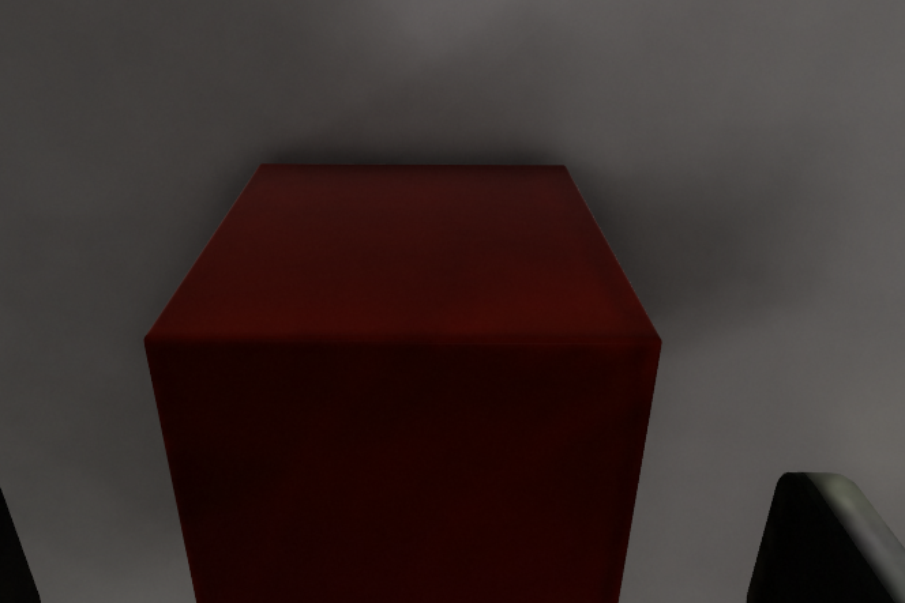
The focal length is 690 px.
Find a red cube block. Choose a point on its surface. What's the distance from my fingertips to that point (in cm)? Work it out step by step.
Where the fingertips would meet: at (394, 465), depth ≈ 8.1 cm
Red cube block: at (498, 396), depth ≈ 7.0 cm
Forward = object depth - fingertip depth = 7.0 - 8.1 = -1.1 cm
Right of the fingertips ≈ 1.1 cm
Down from the fingertips ≈ -1.1 cm
Total distance = √(forward² + right² + down²) = √((-1.1)² + 1.1² + (-1.1)²) = 1.9 cm
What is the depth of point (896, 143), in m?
0.111
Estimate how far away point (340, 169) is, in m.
0.111
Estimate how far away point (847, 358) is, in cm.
12.9
